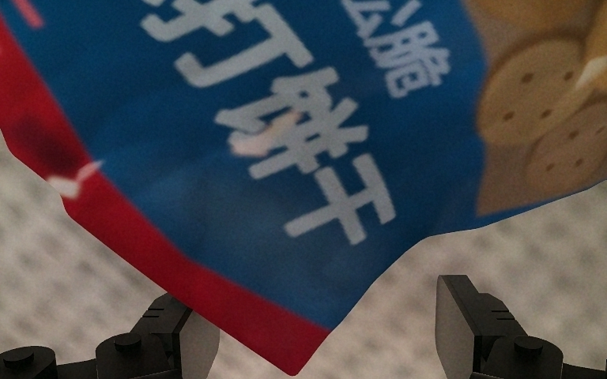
How far away from the viewer does point x=24, y=64 sit, in centimeters? approx. 12.5 centimetres
What's the camera depth reading for point x=73, y=155, in centimeters? approx. 12.5 centimetres
Depth of point x=416, y=158 from the viewer, in centimeters? approx. 11.3 centimetres
Tell me the distance between point x=466, y=313 and point x=24, y=64. Give it in centimeters. approx. 11.1 centimetres
Is point x=466, y=313 in excess of 9.3 centimetres from the lens? Yes or no? yes
Say how far point x=73, y=155 is from point x=258, y=90. Give it in centimeters. approx. 4.6 centimetres
